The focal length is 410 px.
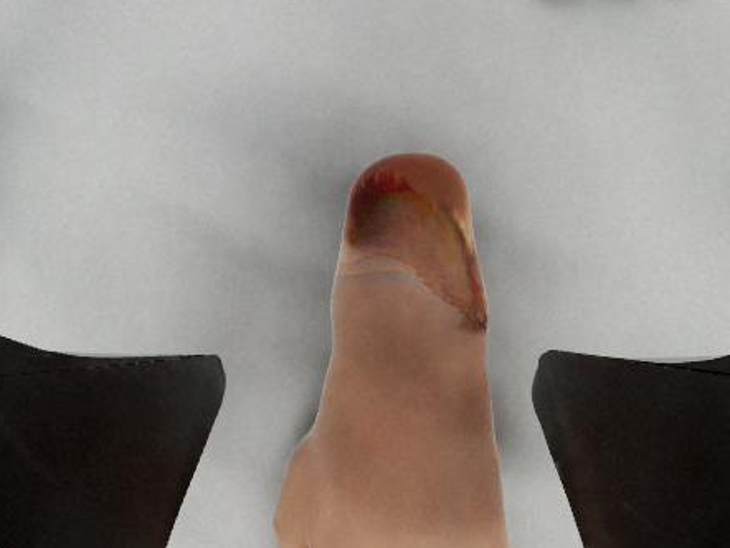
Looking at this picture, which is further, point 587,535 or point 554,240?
point 554,240

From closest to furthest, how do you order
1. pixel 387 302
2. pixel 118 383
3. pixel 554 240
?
pixel 118 383 → pixel 387 302 → pixel 554 240

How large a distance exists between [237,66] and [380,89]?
6.8 centimetres

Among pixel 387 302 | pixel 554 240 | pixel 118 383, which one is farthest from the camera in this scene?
pixel 554 240

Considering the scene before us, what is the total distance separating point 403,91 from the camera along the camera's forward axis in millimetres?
158

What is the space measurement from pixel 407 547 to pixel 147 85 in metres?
0.220

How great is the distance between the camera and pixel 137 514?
0.064m

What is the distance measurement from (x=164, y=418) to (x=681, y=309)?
19.7 centimetres

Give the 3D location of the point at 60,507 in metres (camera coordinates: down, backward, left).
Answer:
(0.036, -0.043, 0.047)

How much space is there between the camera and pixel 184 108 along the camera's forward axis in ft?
0.539

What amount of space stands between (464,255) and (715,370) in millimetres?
65

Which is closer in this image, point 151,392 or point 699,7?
point 151,392

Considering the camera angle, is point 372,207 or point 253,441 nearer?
point 372,207

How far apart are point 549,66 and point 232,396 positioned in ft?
0.650

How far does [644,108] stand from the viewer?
5.96 inches

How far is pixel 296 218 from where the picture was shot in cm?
15.6

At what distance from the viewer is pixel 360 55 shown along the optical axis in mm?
161

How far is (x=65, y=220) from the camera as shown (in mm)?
164

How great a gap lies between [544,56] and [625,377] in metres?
0.155

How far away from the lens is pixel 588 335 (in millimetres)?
146

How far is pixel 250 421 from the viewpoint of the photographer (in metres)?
0.151

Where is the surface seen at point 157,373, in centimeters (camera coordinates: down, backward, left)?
(2.2, -8.0, 4.5)

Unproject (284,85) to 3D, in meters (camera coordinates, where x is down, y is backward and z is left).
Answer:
(-0.082, -0.162, 0.036)
